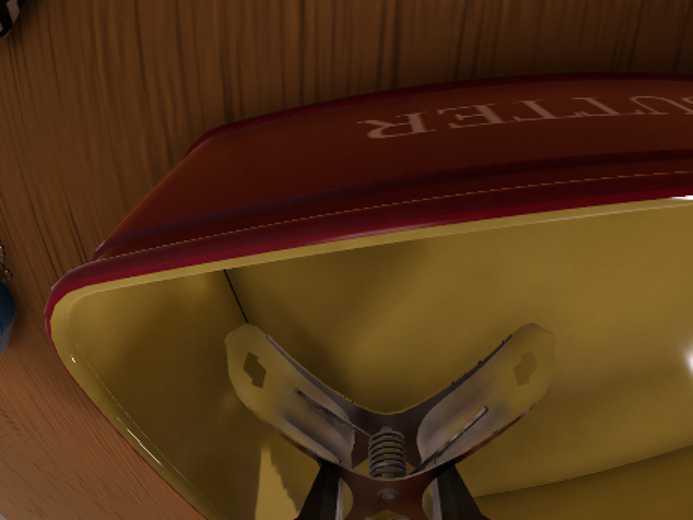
**Question:** Depth reading at the point at (x=143, y=302)? I need it in cm.
**Answer:** 7.0 cm

**Question:** Depth estimate for the point at (x=683, y=418), please. I need it in cm.
**Answer:** 13.9 cm

**Question:** need distance the silver metal clip near (x=441, y=432) to the point at (x=143, y=302)
I need it in cm.
**Answer:** 8.0 cm

**Question:** Say the depth of the point at (x=293, y=122). I need it in cm.
**Answer:** 7.7 cm

